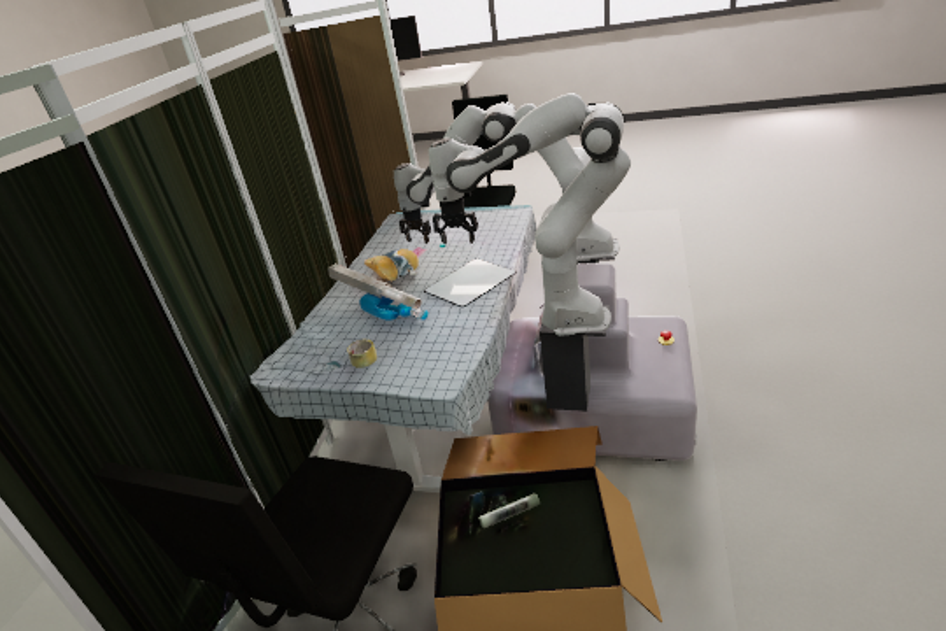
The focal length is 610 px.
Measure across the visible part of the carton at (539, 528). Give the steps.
True size ≈ 58.8 cm
Edges: (438, 528), (637, 528)
Apparent size = 637 − 438 = 199 px
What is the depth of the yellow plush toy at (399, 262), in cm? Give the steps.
True size ≈ 19.1 cm
Edges: (373, 270), (418, 258)
Apparent size = √((418 − 373)² + (270 − 258)²) = 47 px
Depth = focal length × true size / apparent size = 610 × 19.1 / 47 = 247.9 cm
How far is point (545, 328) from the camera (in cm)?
201.4
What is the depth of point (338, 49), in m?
2.854
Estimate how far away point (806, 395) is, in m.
2.461
